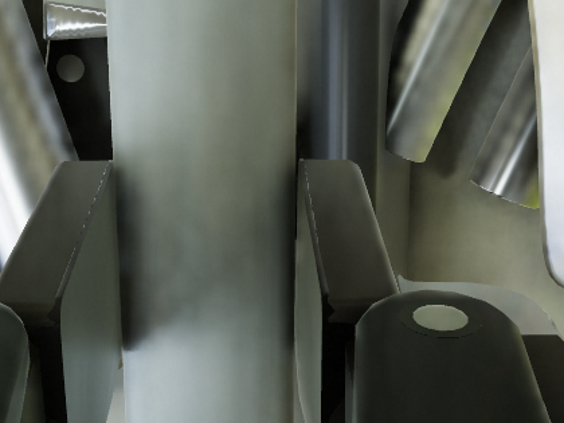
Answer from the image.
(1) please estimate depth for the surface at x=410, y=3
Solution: 7.9 in.
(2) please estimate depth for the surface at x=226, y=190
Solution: 4.3 in.
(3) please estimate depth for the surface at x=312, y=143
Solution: 8.1 in.
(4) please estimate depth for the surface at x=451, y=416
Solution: 2.4 in.
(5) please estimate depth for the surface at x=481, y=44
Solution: 8.6 in.
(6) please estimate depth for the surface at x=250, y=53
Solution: 4.2 in.
